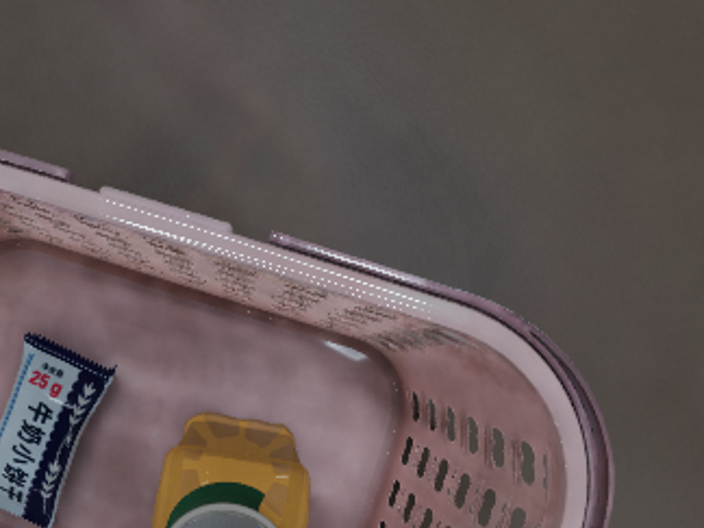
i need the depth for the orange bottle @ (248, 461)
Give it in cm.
approx. 25.5 centimetres
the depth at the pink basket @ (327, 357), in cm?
approx. 36.2 centimetres
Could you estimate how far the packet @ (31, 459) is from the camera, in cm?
approx. 31.8 centimetres
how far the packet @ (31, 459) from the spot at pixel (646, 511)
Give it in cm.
approx. 33.4 centimetres
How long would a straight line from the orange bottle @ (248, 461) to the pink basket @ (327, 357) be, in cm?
approx. 11.3 centimetres
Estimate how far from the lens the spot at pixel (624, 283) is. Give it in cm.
approx. 39.0 centimetres
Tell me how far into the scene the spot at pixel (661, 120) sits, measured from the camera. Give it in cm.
approx. 39.9 centimetres
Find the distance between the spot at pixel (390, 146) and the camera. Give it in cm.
approx. 37.6 centimetres
